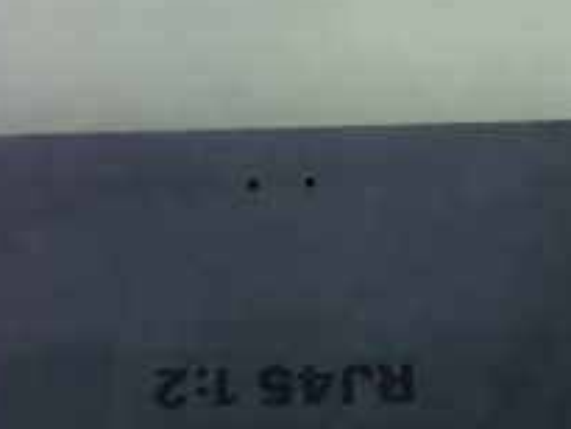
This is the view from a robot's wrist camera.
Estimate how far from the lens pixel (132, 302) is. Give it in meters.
0.135 metres.
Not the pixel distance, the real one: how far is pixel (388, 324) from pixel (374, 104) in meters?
0.035 metres.
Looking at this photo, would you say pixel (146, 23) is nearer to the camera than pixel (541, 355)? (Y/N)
N.
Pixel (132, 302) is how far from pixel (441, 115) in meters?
0.041 metres.
